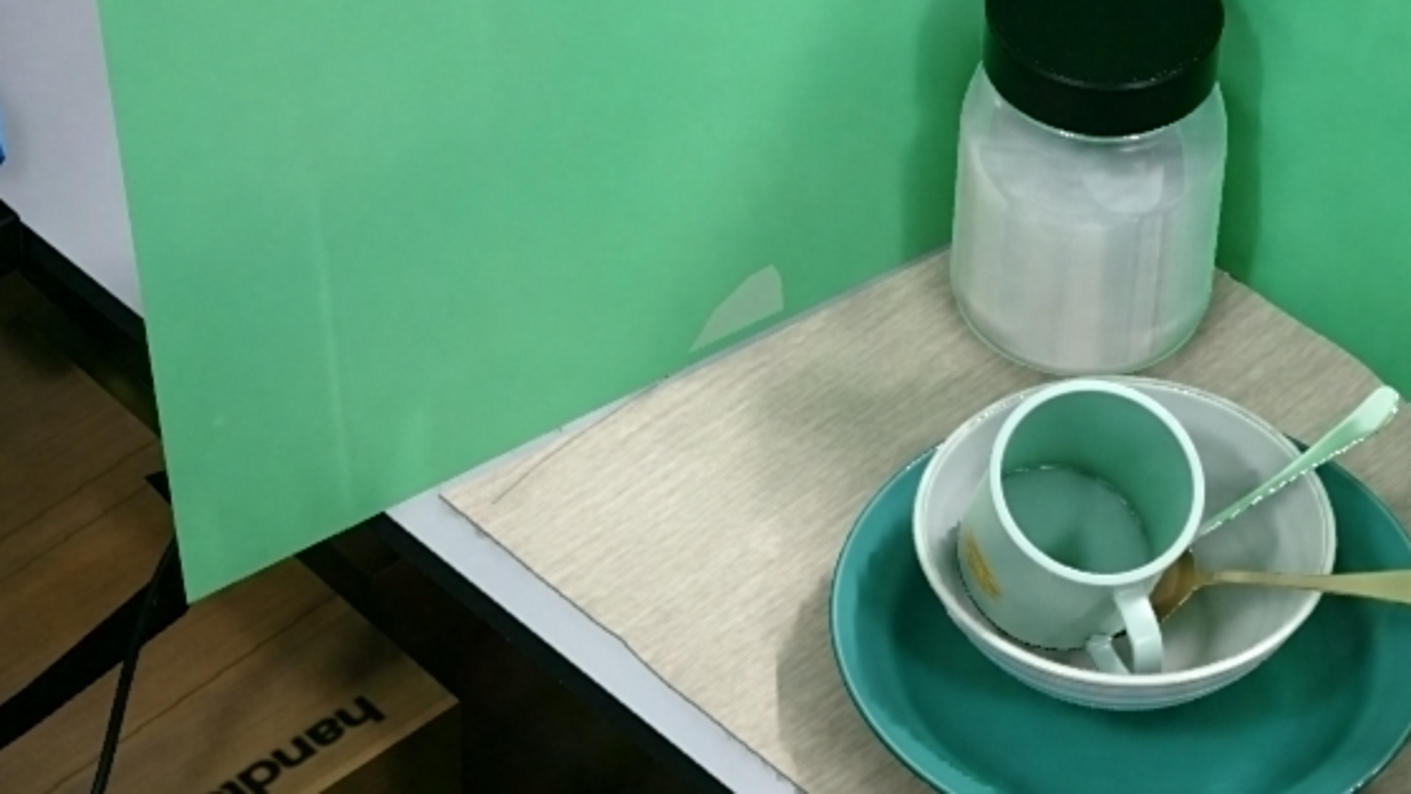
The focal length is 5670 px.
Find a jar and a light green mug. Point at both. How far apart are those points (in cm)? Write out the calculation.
Jar: pixel (1135, 278), depth ≈ 240.4 cm
Light green mug: pixel (1062, 480), depth ≈ 232.1 cm
Difference in the image plane ≈ 8.5 cm
Depth difference = 240.4 - 232.1 = 8.3 cm
Distance = sqrt(difference in the image plane^2 + depth difference^2) = sqrt(8.5^2 + 8.3^2) = 11.9 cm
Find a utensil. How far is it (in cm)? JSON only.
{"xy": [1371, 419], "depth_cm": 230.0}
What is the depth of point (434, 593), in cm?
264.3
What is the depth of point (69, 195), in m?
2.502
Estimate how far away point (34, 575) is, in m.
2.568
